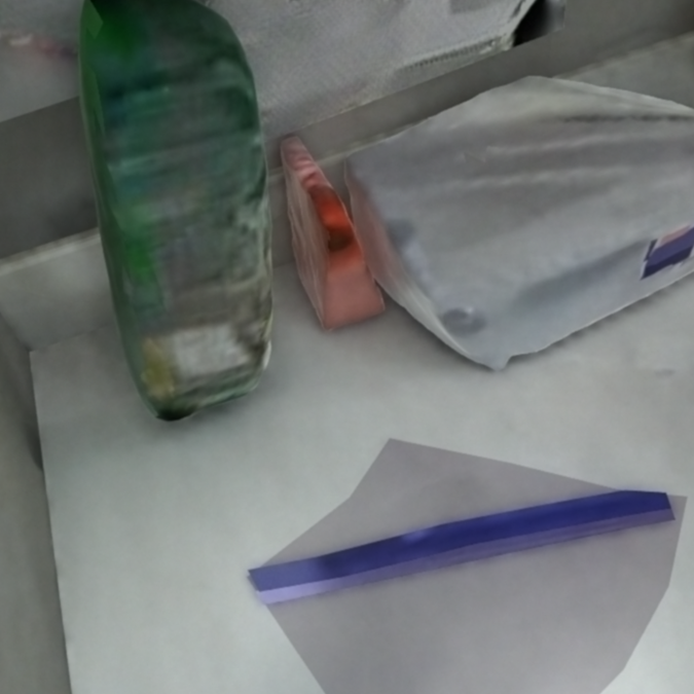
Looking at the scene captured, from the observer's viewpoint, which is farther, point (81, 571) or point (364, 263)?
point (364, 263)

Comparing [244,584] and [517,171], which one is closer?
[244,584]

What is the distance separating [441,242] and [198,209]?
16.8cm

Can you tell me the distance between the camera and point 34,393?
2.032 feet

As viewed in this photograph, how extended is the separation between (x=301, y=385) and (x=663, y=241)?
0.288 m

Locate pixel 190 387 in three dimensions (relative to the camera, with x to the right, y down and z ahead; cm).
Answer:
(-11.3, 2.9, 52.1)

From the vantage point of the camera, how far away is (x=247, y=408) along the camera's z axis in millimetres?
581

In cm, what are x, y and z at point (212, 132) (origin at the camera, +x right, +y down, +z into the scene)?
(-8.4, -13.4, 45.5)

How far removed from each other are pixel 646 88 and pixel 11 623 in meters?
0.681

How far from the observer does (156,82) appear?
1.436 feet

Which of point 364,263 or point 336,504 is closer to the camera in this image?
point 336,504

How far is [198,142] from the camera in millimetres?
456

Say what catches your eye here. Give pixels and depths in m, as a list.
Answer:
- white plastic package (661, 189): 0.522 m
- pink packet (307, 193): 0.545 m
- flat zip bag (448, 660): 0.434 m
- green bag (157, 109): 0.445 m

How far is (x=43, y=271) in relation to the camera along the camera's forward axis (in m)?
0.600

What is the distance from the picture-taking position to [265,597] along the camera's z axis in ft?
1.552

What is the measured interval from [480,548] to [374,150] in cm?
31.6

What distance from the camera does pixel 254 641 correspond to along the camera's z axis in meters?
0.458

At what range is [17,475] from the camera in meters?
0.508
